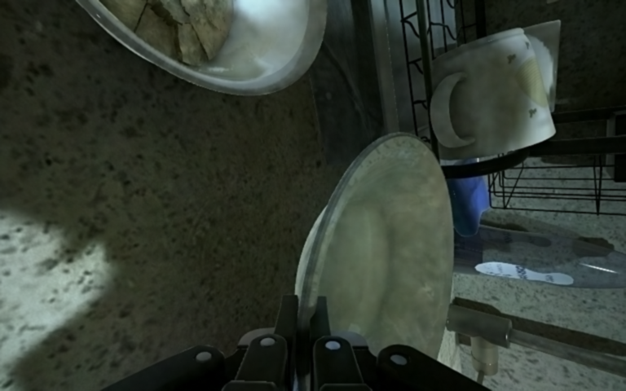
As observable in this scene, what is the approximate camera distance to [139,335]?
166mm

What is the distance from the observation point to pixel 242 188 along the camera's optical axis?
0.706 feet

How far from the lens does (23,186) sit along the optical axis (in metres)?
0.13

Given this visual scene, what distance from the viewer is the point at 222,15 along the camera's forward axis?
18.4 centimetres

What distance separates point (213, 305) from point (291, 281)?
0.07 meters

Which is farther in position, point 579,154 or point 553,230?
point 553,230

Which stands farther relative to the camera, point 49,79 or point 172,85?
point 172,85

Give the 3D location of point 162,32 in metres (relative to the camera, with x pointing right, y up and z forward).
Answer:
(-0.077, 0.084, 0.148)

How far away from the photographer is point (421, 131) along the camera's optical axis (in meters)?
0.38

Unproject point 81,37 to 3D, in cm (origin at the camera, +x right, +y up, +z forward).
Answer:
(-11.5, 7.8, 14.3)

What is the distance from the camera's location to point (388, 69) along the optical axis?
0.880 ft

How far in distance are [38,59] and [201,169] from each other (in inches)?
3.56

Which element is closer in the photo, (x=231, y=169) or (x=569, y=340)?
(x=231, y=169)

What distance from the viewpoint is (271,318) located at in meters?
0.24

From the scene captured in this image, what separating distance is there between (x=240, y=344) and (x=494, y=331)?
593 millimetres

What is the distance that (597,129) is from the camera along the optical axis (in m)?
0.40

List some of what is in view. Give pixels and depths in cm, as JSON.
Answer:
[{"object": "black dish rack", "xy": [569, 148], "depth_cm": 26.6}, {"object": "faucet", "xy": [518, 339], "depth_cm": 51.1}, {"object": "food portion", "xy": [193, 54], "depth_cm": 16.5}, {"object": "white bowl", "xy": [257, 41], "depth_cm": 18.5}, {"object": "white mug", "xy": [509, 89], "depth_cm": 24.9}]

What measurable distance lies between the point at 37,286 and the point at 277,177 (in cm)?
15.6
